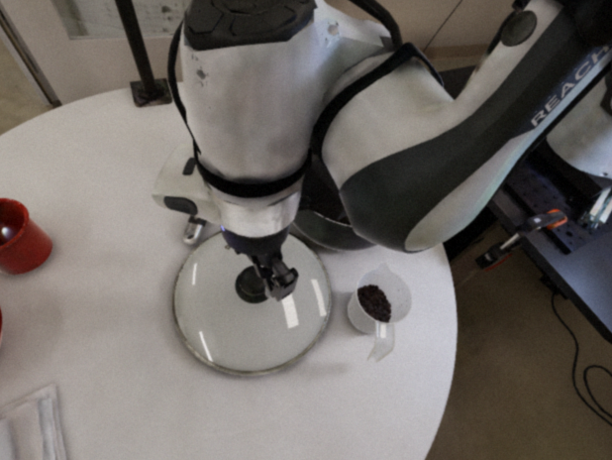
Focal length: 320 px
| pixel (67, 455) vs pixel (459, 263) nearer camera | Pixel (67, 455) |
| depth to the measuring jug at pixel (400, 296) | 493 mm |
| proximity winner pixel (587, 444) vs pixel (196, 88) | Pixel (196, 88) |
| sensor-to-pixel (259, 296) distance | 483 mm |
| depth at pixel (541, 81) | 141 mm |
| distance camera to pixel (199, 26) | 164 mm |
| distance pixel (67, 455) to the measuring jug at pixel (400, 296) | 473 mm |
